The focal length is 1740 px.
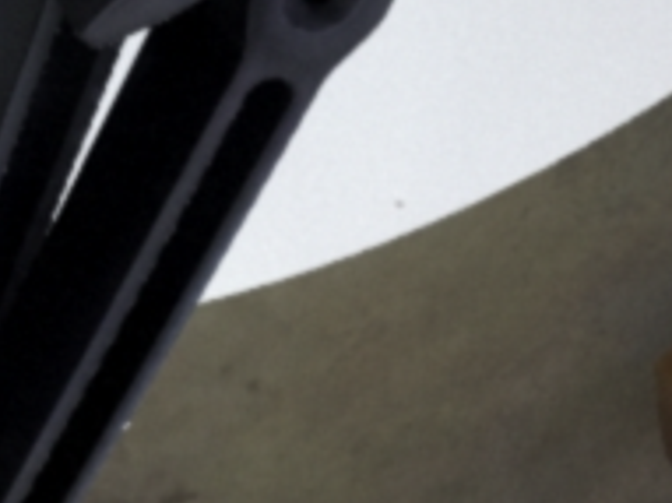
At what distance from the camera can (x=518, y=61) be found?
697 millimetres

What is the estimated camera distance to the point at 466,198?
74.2cm

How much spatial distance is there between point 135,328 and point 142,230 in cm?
2.8

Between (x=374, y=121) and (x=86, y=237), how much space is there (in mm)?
390

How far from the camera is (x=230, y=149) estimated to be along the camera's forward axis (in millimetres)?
287

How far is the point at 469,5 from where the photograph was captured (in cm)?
66.0

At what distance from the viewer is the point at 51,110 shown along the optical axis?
29.7 centimetres

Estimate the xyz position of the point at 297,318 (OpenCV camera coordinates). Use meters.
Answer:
(-0.044, 0.076, 1.978)

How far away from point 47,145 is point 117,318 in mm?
33

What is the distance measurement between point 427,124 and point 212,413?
1361 mm

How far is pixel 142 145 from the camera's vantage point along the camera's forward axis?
0.28 meters

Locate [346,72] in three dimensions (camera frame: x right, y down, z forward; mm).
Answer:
(4, -66, 652)

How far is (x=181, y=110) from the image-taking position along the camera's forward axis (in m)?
0.28

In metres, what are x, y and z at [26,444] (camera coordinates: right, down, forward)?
(-0.055, 0.035, 0.307)

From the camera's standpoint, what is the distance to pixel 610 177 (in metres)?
2.09

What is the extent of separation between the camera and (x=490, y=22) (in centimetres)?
67.3
